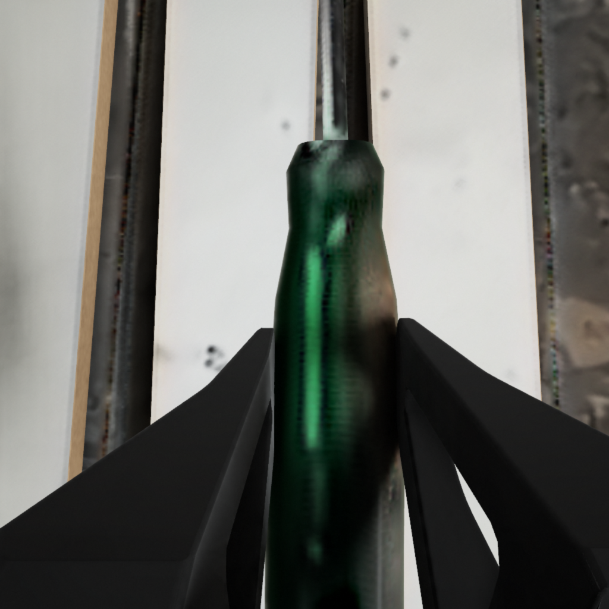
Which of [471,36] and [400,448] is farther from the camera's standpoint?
[471,36]

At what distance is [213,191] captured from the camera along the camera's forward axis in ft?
0.82

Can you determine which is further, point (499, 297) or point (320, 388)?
point (499, 297)

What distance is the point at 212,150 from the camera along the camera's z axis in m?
0.25

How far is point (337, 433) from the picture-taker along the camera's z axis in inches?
4.67

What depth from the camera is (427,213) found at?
24.8cm

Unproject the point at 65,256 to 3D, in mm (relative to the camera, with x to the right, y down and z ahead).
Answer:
(-96, -19, 250)

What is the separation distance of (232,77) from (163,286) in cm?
9.0

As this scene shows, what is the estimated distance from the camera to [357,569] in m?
0.12

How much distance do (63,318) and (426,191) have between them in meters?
0.15

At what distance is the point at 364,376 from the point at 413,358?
0.02m

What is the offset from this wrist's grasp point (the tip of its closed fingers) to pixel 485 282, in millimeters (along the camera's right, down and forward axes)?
(66, -18, 120)

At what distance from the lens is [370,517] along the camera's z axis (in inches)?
4.67

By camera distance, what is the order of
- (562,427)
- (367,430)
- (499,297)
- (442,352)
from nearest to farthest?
1. (562,427)
2. (442,352)
3. (367,430)
4. (499,297)

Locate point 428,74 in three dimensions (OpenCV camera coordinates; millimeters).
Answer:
(50, -93, 251)

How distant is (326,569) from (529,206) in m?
0.18

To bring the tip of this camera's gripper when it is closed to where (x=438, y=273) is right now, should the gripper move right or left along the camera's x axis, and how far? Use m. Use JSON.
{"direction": "right", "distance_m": 0.047}

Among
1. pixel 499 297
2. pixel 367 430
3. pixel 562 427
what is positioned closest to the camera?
pixel 562 427

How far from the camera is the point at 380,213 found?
0.13 meters

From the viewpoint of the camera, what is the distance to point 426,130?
0.819ft

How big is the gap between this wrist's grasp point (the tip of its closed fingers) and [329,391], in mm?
10

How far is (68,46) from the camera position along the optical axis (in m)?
0.25

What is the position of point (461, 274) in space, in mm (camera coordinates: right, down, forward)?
(62, -12, 247)

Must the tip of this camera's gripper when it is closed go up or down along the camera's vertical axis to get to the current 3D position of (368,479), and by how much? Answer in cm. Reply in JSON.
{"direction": "down", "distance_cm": 2.4}

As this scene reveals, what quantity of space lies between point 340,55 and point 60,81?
0.548 ft

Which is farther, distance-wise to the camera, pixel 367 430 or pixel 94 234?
pixel 94 234

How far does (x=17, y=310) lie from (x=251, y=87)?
0.13m
